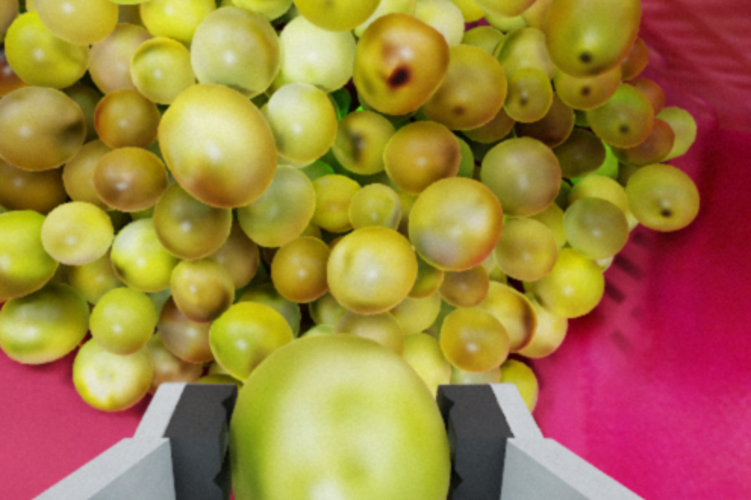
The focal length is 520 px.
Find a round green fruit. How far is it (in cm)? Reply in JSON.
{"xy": [330, 441], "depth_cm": 7.8}
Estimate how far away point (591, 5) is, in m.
0.236
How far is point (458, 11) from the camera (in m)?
0.270
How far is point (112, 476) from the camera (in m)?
0.078
